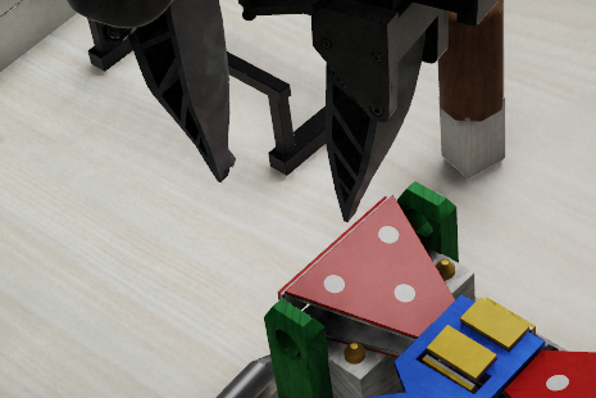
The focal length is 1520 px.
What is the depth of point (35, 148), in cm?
66.5
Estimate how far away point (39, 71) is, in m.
0.700
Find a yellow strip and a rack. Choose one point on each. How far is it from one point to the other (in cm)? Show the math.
Yellow strip: pixel (465, 357), depth: about 47.8 cm
Rack: pixel (310, 135), depth: about 63.2 cm
Difference across the image: about 9.5 cm
Depth difference = 63.2 - 47.8 = 15.4 cm
Straight-line distance = sqrt(difference across the image^2 + depth difference^2) = sqrt(9.5^2 + 15.4^2) = 18.1 cm
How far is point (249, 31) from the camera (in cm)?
69.6
